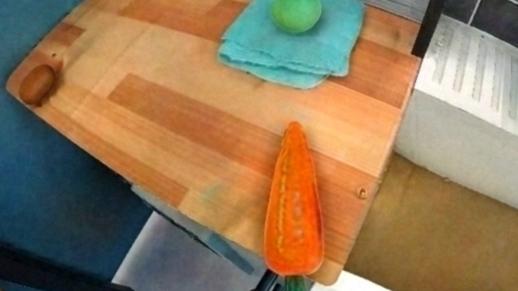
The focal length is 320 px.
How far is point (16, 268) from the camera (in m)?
0.291
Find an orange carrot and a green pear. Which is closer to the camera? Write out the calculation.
Orange carrot: pixel (292, 227), depth ~ 15.6 cm
Green pear: pixel (288, 12), depth ~ 23.0 cm
Comparison: 15.6 < 23.0
Closer: orange carrot
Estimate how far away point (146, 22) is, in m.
0.281
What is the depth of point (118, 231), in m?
0.591
